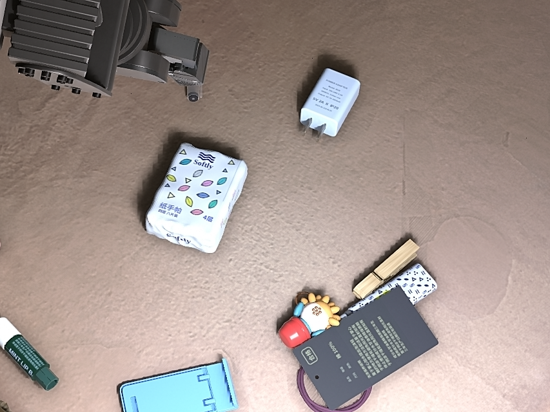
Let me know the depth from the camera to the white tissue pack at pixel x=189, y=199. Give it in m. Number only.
0.849
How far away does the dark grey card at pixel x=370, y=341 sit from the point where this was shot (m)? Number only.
0.810
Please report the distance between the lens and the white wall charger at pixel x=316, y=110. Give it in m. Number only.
0.901
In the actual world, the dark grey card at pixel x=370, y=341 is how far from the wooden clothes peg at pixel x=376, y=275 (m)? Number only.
0.054
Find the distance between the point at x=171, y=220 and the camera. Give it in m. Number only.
0.837
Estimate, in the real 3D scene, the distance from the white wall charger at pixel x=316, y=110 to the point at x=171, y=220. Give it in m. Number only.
0.157
